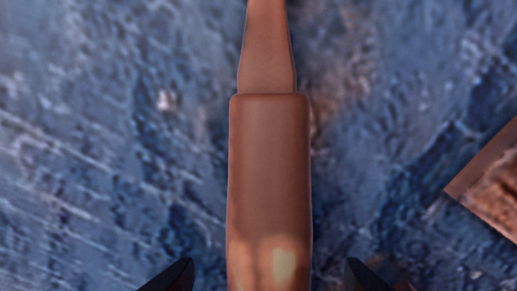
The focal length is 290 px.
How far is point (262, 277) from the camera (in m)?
0.098
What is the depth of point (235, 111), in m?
0.091
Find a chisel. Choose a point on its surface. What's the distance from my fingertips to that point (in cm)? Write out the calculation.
Where the fingertips would meet: at (269, 269), depth ≈ 11.2 cm
Chisel: at (282, 168), depth ≈ 9.1 cm
Ahead = object depth - fingertip depth = 9.1 - 11.2 = -2.1 cm
Right of the fingertips ≈ 0.5 cm
Down from the fingertips ≈ -3.9 cm
Distance = √(ahead² + right² + down²) = √((-2.1)² + 0.5² + (-3.9)²) = 4.5 cm
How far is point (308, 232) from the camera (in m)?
0.102
